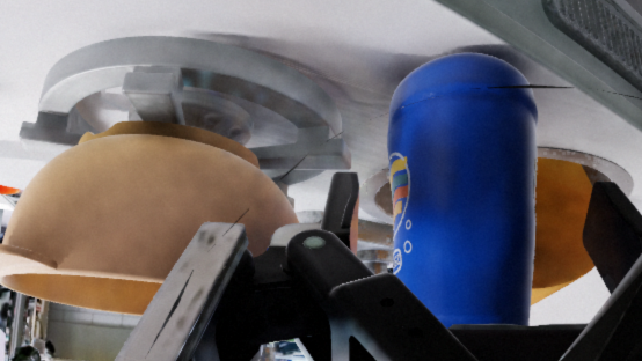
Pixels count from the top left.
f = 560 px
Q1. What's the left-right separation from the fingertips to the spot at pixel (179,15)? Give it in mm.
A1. 90 millimetres left or so.

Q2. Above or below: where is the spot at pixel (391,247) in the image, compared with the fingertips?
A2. In the image, the spot at pixel (391,247) is below the fingertips.

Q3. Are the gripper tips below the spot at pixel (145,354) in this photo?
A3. No.

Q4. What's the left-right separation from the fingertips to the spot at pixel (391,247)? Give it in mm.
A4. 24 millimetres left or so.

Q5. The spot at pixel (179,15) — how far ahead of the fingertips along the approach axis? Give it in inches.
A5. Roughly 0.6 inches ahead of the tips.

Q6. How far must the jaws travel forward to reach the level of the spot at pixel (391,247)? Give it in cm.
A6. 18.5 centimetres.

